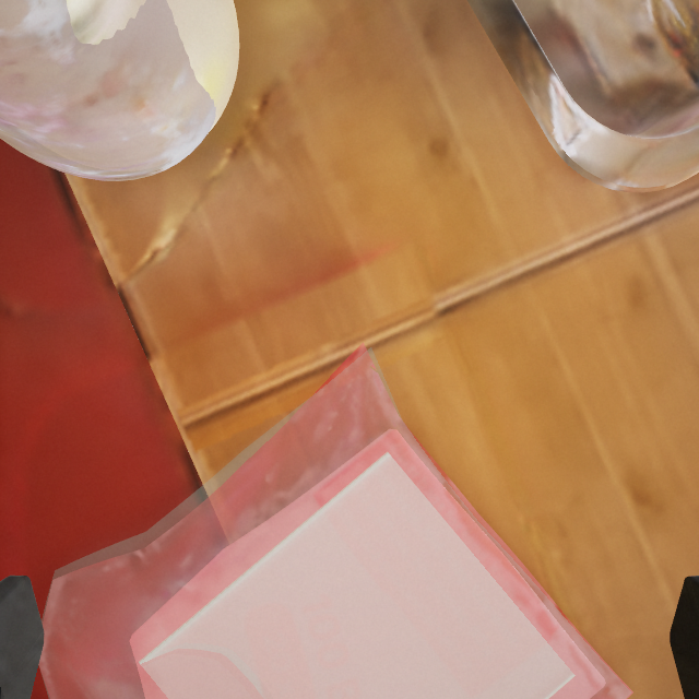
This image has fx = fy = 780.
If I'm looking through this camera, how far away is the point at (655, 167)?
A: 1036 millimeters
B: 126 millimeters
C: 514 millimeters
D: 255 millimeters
D
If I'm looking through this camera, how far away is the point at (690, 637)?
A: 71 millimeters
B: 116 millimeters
B
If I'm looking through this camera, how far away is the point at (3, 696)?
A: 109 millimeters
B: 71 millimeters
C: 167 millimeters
A
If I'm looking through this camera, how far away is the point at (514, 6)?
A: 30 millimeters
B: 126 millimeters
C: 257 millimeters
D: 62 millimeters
C
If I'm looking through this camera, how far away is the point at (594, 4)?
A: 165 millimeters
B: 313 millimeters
B
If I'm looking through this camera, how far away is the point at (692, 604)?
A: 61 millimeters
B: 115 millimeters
B
